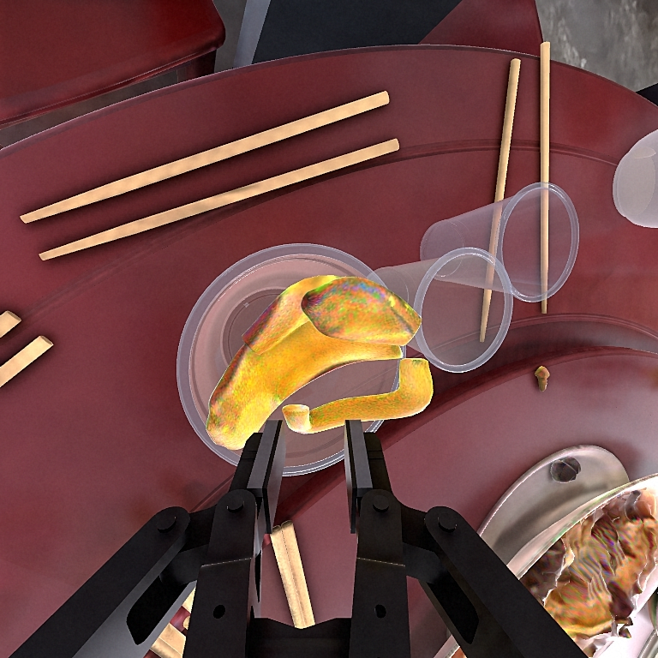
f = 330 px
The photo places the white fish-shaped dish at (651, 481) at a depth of 342 millimetres.
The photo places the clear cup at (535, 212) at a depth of 215 millimetres.
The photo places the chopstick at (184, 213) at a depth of 189 millimetres.
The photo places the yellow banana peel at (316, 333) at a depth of 181 millimetres.
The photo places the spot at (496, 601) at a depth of 78 millimetres.
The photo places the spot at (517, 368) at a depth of 278 millimetres.
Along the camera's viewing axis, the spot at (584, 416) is 322 millimetres out.
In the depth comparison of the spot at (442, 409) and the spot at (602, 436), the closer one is the spot at (442, 409).
